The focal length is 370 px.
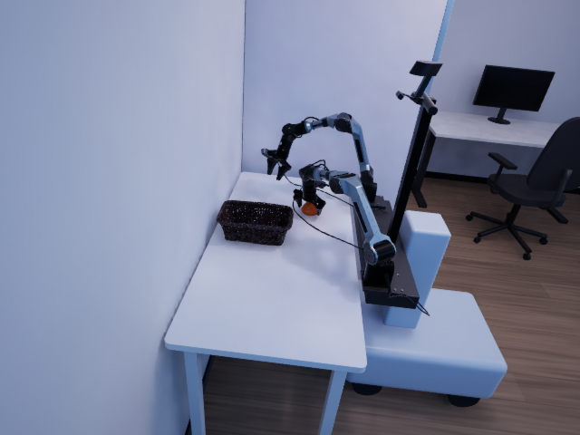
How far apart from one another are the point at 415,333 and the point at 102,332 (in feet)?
4.620

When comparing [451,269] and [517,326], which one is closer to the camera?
[517,326]

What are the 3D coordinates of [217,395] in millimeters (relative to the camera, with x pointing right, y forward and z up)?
(-340, 1740, -831)

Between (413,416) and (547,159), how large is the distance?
6.240 ft

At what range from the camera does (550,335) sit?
7.355ft

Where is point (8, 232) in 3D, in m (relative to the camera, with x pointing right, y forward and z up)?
(-0.356, 0.471, -0.019)

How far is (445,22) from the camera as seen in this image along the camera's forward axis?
1.688 metres

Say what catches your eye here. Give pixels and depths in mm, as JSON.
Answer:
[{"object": "dark brown woven basket", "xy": [243, 227], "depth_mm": 1456}]

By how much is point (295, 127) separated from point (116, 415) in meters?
1.296

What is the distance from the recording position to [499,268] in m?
2.775

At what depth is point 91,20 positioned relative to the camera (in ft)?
1.934

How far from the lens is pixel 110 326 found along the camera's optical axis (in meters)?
0.771

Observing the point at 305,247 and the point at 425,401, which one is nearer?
the point at 305,247

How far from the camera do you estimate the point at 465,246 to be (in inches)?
117.50

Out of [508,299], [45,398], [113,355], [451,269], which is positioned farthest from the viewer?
[451,269]

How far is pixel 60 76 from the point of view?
1.750ft

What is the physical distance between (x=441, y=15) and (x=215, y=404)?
203.8 centimetres

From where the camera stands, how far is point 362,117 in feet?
6.336
